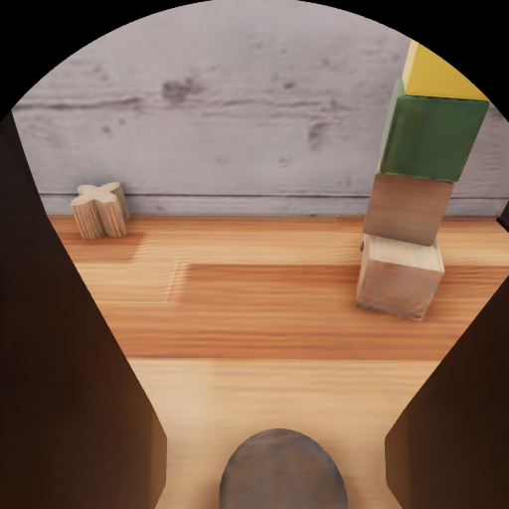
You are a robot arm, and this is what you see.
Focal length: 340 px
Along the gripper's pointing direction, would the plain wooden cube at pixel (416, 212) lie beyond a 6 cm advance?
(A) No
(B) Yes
A
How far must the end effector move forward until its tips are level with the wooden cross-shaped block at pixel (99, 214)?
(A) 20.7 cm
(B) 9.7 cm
B
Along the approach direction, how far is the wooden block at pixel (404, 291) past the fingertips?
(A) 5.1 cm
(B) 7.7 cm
A
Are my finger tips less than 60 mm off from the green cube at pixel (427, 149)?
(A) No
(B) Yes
A
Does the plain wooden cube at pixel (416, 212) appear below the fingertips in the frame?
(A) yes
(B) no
B
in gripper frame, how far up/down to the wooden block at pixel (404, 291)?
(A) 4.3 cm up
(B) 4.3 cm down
A
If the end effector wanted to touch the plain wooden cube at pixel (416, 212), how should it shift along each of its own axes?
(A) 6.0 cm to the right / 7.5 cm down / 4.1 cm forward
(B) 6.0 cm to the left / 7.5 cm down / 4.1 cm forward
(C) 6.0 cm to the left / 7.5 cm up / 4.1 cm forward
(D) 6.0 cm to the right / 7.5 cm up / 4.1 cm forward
D
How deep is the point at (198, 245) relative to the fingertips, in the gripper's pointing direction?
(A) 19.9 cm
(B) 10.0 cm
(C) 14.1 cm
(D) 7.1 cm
B
